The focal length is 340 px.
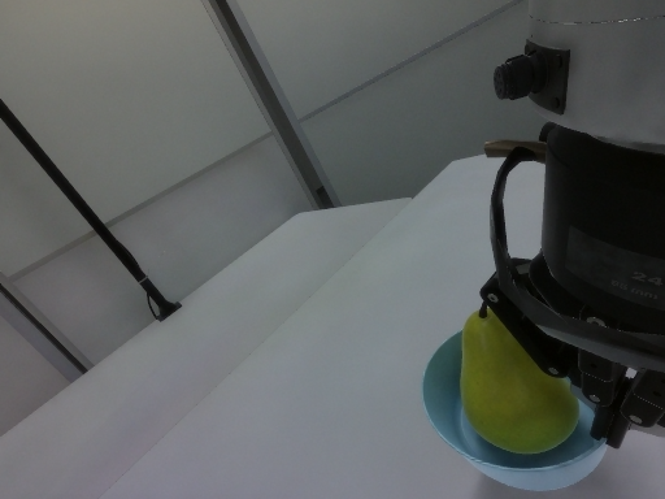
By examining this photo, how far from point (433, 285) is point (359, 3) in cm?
113.0

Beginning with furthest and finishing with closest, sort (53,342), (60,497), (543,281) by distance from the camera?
(53,342), (60,497), (543,281)

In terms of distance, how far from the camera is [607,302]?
0.100 meters

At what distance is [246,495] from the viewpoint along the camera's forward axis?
0.370m

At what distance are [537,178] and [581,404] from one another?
0.547 meters

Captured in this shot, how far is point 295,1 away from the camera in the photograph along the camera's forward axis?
120.5 cm

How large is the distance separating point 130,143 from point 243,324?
733 mm

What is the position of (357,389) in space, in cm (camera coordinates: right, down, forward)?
(3.2, 17.4, 42.3)

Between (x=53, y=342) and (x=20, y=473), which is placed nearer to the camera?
(x=20, y=473)

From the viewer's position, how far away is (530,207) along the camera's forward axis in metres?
0.590

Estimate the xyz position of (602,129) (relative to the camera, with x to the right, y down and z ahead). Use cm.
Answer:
(5.8, -2.6, 7.3)

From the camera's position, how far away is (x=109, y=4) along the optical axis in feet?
3.384

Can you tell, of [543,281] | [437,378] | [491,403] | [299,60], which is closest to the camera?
[543,281]

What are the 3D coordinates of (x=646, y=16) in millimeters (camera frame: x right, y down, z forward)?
(53, -39, 58)

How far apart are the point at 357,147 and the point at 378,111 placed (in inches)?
6.31

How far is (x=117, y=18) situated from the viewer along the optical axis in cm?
104.4

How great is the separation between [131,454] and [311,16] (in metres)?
1.367

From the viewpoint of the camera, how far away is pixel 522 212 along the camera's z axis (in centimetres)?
58.7

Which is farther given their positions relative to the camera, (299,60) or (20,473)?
(299,60)

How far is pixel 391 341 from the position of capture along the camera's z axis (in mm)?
469

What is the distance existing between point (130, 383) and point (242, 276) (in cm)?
38.9

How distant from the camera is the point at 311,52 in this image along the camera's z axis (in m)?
1.271

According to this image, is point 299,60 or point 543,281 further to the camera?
point 299,60
